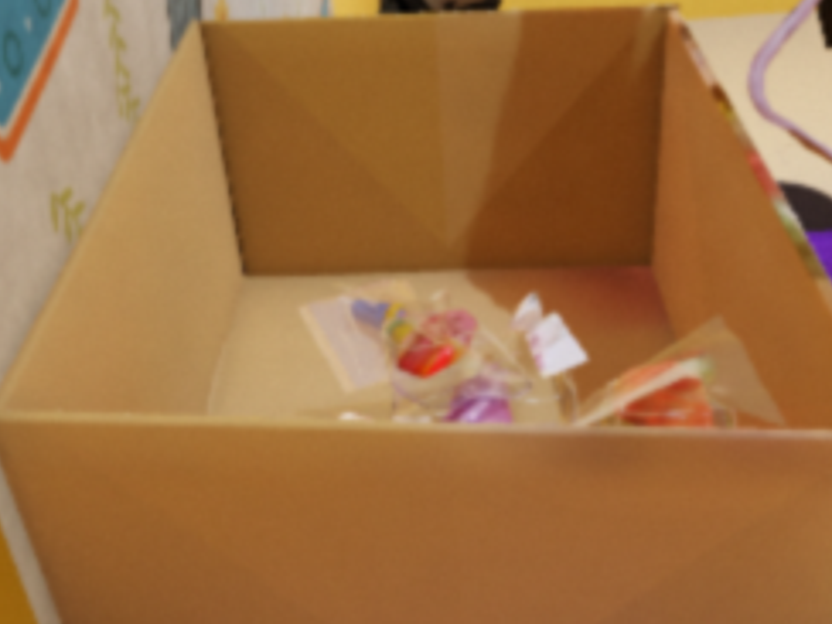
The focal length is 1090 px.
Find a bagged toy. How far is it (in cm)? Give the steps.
Position in the image: (462, 363)
Opposite edges: (389, 376), (463, 310)
Size in the image = sqrt((463 - 389)^2 + (376 - 310)^2) = 99 px
Actual size: about 5.0 cm
Depth = focal length * actual size / size in the image = 1090 * 5.0 / 99 = 55.1 cm
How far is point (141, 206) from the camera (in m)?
0.53
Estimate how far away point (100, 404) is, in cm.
45.8
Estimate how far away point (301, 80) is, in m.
0.69
